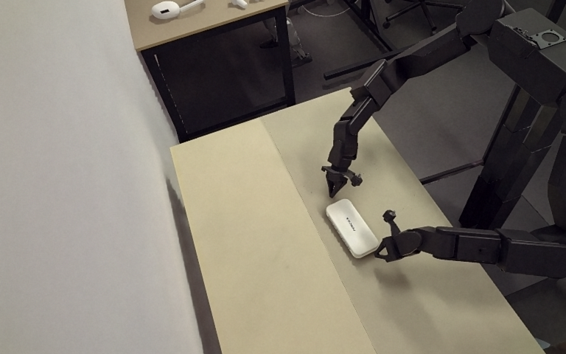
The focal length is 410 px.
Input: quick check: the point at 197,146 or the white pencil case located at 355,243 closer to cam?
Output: white pencil case located at 355,243
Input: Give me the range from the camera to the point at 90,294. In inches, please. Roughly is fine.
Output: 23
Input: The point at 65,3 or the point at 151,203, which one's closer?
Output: point at 65,3
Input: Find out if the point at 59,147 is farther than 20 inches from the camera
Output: yes
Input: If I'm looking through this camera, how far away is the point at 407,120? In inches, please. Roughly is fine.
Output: 103
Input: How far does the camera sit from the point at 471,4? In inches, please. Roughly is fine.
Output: 46
